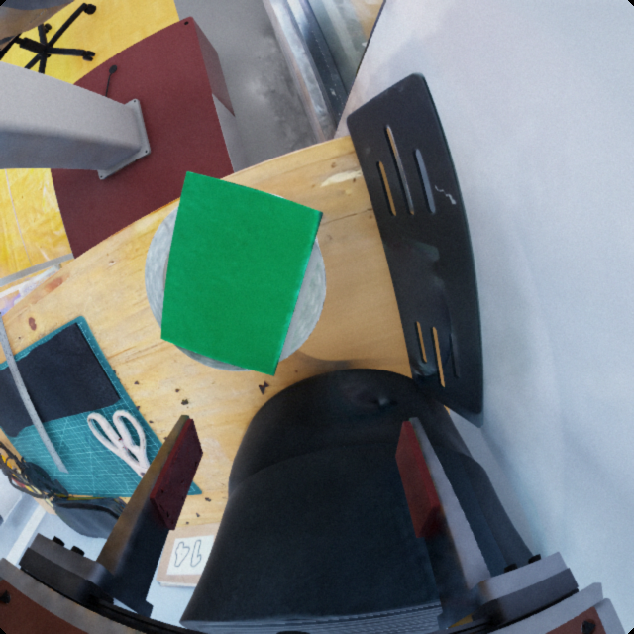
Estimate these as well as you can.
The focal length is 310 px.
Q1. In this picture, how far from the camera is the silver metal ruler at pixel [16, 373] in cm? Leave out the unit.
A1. 29.8

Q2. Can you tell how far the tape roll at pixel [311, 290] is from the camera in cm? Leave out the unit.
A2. 16.7

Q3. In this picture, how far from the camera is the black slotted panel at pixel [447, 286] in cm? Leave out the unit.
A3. 20.1

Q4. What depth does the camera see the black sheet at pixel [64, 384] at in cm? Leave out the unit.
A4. 30.4

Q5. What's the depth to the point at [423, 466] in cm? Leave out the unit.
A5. 9.1

